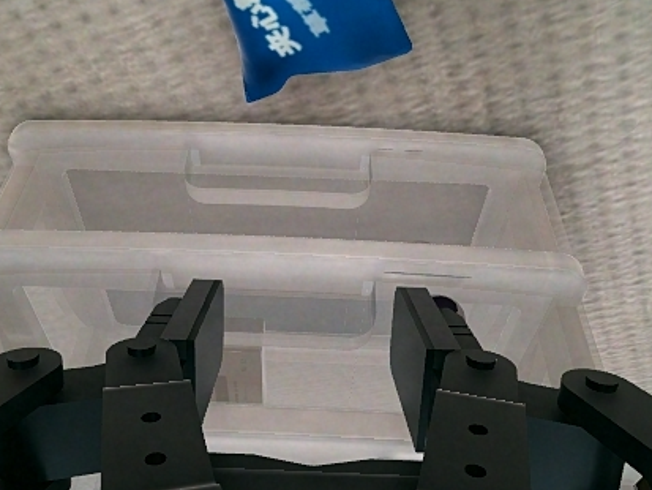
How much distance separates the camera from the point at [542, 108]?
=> approximately 247 millimetres
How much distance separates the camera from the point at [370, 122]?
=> approximately 251 millimetres
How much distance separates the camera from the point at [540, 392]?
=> approximately 114 millimetres
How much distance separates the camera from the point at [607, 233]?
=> approximately 299 millimetres
